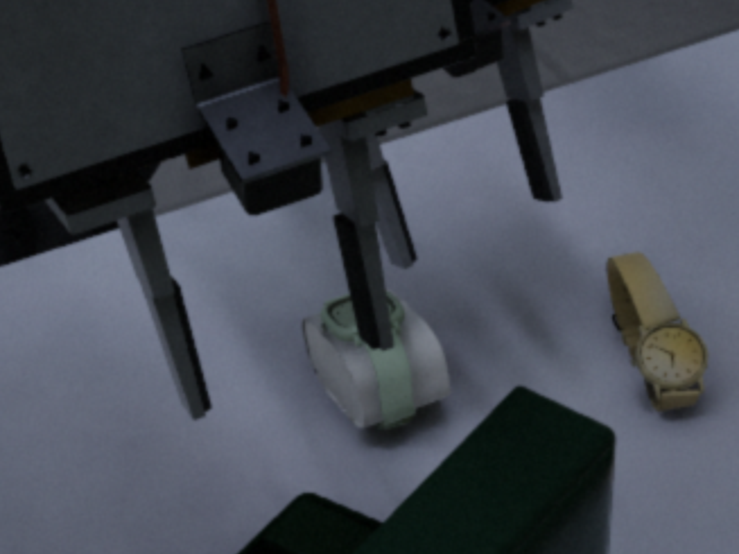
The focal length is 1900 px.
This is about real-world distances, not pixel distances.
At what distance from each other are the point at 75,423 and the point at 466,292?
201 millimetres

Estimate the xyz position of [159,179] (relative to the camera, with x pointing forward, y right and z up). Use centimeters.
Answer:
(243.5, -27.0, 12.5)

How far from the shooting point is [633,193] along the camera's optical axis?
98.7cm

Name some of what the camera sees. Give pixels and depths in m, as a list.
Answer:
- white watch cushion [340,367]: 0.848 m
- cream watch [654,347]: 0.840 m

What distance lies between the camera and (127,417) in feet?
2.917

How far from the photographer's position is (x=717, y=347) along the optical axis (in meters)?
0.880

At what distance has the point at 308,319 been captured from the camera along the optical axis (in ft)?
2.855

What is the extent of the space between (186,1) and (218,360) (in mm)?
395

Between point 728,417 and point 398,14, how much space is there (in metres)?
0.343

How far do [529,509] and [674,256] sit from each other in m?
0.358

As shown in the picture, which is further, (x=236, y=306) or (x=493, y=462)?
(x=236, y=306)

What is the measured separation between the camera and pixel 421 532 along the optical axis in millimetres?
600

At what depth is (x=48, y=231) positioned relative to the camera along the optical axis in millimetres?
1400

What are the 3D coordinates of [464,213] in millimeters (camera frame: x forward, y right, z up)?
(990, 49, 33)

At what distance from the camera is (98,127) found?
541mm

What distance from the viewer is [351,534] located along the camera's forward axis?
0.753m

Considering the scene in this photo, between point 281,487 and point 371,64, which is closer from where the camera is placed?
point 371,64
